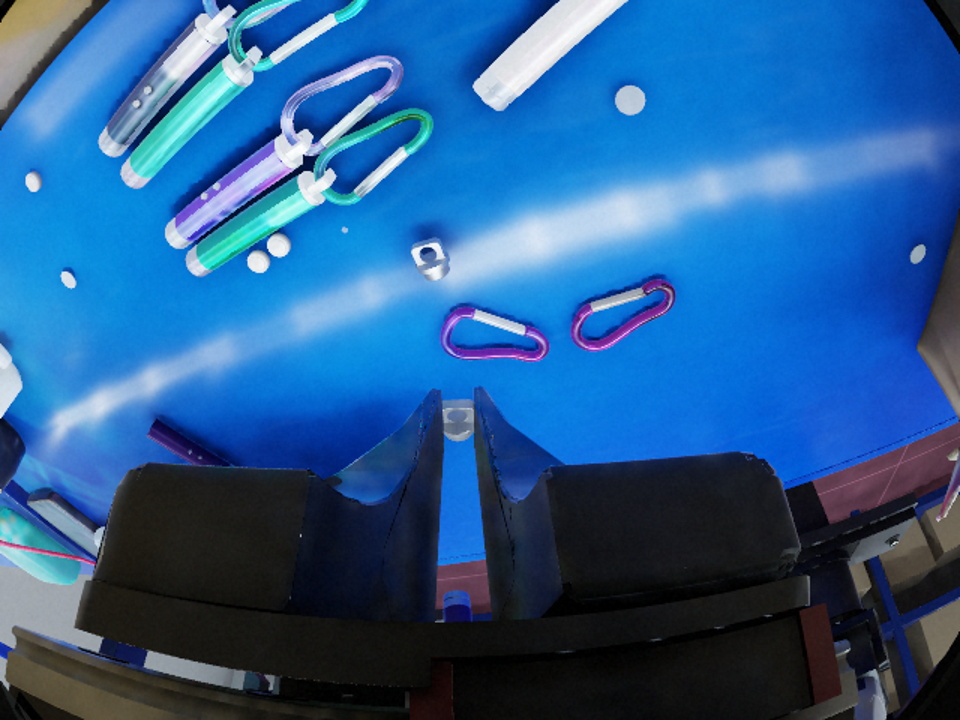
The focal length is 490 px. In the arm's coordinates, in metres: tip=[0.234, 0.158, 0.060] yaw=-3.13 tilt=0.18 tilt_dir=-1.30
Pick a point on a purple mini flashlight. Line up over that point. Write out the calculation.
Purple mini flashlight: at (186, 221)
Spot straight below the gripper: (463, 278)
Offset right in the image ≈ -0.101 m
Offset up in the image ≈ 0.037 m
Image right, in the arm's axes = (cos(yaw), sin(yaw)) = (cos(-3.13), sin(-3.13)) = (-1.000, -0.012)
Image up, in the arm's axes = (-sin(yaw), cos(yaw)) = (0.012, -1.000)
Move = offset right × image right + offset up × image up = -0.101 × (-1.000, -0.012) + 0.037 × (0.012, -1.000) = (0.101, -0.036) m
New position = tip + move = (0.234, 0.158) + (0.101, -0.036) = (0.335, 0.122) m
Distance to move = √(0.101² + (-0.036)²) = 0.107 m
Already lined up (within 0.02 m)? 0.107 ≥ 0.02, so no
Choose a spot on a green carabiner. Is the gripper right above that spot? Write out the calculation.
Green carabiner: at (347, 201)
Spot straight below the gripper: (463, 278)
Offset right in the image ≈ -0.039 m
Offset up in the image ≈ 0.036 m
Image right, in the arm's axes = (cos(yaw), sin(yaw)) = (cos(-3.13), sin(-3.13)) = (-1.000, -0.012)
Image up, in the arm's axes = (-sin(yaw), cos(yaw)) = (0.012, -1.000)
Move = offset right × image right + offset up × image up = -0.039 × (-1.000, -0.012) + 0.036 × (0.012, -1.000) = (0.039, -0.036) m
New position = tip + move = (0.234, 0.158) + (0.039, -0.036) = (0.273, 0.122) m
Distance to move = √(0.039² + (-0.036)²) = 0.053 m
Lined up (within 0.02 m)? 0.053 ≥ 0.02, so no
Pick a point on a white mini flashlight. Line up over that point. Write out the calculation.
White mini flashlight: at (527, 56)
Spot straight below the gripper: (463, 278)
Offset right in the image ≈ 0.020 m
Offset up in the image ≈ 0.085 m
Image right, in the arm's axes = (cos(yaw), sin(yaw)) = (cos(-3.13), sin(-3.13)) = (-1.000, -0.012)
Image up, in the arm's axes = (-sin(yaw), cos(yaw)) = (0.012, -1.000)
Move = offset right × image right + offset up × image up = 0.020 × (-1.000, -0.012) + 0.085 × (0.012, -1.000) = (-0.019, -0.085) m
New position = tip + move = (0.234, 0.158) + (-0.019, -0.085) = (0.215, 0.073) m
Distance to move = √((-0.019)² + (-0.085)²) = 0.087 m
Already lined up (within 0.02 m)? 0.087 ≥ 0.02, so no
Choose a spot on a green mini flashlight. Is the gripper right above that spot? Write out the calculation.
Green mini flashlight: at (275, 213)
Spot straight below the gripper: (463, 278)
Offset right in the image ≈ -0.064 m
Offset up in the image ≈ 0.037 m
Image right, in the arm's axes = (cos(yaw), sin(yaw)) = (cos(-3.13), sin(-3.13)) = (-1.000, -0.012)
Image up, in the arm's axes = (-sin(yaw), cos(yaw)) = (0.012, -1.000)
Move = offset right × image right + offset up × image up = -0.064 × (-1.000, -0.012) + 0.037 × (0.012, -1.000) = (0.064, -0.036) m
New position = tip + move = (0.234, 0.158) + (0.064, -0.036) = (0.298, 0.122) m
Distance to move = √(0.064² + (-0.036)²) = 0.073 m
Lined up (within 0.02 m)? 0.073 ≥ 0.02, so no
